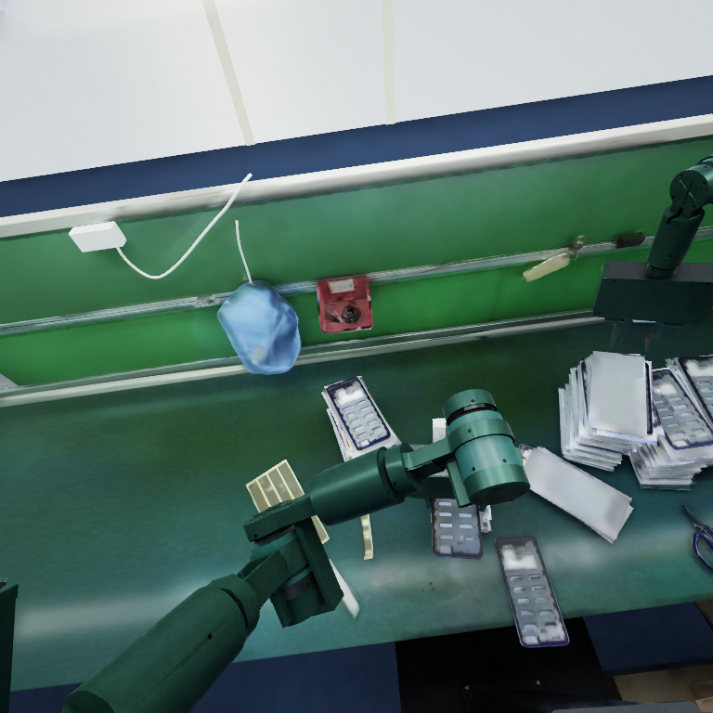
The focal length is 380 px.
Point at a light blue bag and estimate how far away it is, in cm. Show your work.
Pixel: (263, 320)
Edges: (240, 286), (286, 371)
Apparent span = sqrt((286 - 240)**2 + (371 - 286)**2) = 97 px
True span ~ 21.2 cm
Depth = focal length * true span / apparent span = 380 * 21.2 / 97 = 83.1 cm
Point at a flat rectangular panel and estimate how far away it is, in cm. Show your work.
Pixel: (544, 627)
Edges: (508, 598), (551, 585)
Apparent span = sqrt((551 - 508)**2 + (598 - 585)**2) = 45 px
True span ~ 7.8 cm
Depth = focal length * true span / apparent span = 380 * 7.8 / 45 = 65.9 cm
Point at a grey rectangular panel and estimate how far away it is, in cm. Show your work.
Pixel: (356, 414)
Edges: (341, 421), (374, 404)
Apparent span = sqrt((374 - 341)**2 + (421 - 404)**2) = 37 px
True span ~ 7.6 cm
Depth = focal length * true span / apparent span = 380 * 7.6 / 37 = 78.1 cm
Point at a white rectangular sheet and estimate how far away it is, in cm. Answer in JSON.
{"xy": [609, 372], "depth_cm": 73.9}
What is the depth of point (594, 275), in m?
0.906
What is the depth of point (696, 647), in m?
1.144
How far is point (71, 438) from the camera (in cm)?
95.0
